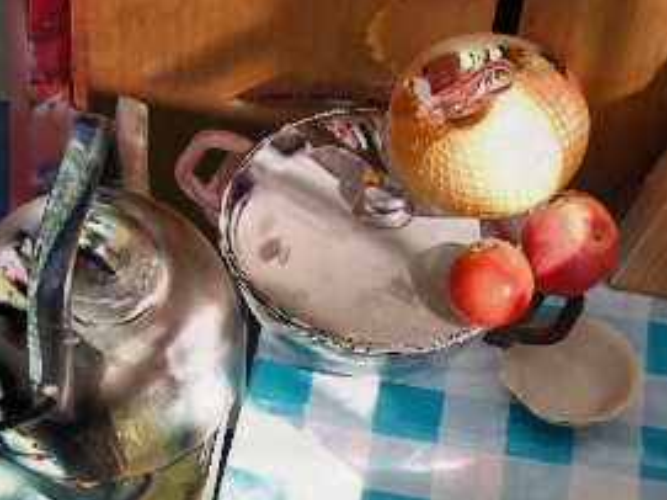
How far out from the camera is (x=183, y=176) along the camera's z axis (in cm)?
185.4

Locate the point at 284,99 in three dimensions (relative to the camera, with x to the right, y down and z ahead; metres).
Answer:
(-0.043, -0.131, 1.948)

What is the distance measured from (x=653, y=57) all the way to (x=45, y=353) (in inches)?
21.62

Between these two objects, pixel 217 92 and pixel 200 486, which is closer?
pixel 200 486

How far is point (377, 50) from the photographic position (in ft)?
6.179

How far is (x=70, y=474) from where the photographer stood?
1.753m

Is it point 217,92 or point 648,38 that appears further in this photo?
point 217,92

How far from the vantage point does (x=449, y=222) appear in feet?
5.990

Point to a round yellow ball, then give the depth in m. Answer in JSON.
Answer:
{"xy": [461, 109], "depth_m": 1.727}

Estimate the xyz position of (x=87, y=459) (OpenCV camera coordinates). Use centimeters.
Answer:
(-19.3, 16.4, 173.7)

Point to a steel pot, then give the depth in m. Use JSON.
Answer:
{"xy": [350, 363], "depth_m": 1.790}

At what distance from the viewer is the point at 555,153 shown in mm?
1756

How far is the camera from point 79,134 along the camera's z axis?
66.51 inches

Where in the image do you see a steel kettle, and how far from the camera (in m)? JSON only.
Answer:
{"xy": [188, 360], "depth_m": 1.728}

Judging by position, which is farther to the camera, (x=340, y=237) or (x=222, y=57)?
(x=222, y=57)

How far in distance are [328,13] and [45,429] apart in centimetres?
42.5

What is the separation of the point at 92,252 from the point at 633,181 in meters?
0.493

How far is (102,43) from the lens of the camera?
76.11 inches

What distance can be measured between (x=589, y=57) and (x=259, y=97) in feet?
0.989

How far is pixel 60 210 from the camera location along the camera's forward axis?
1.642m
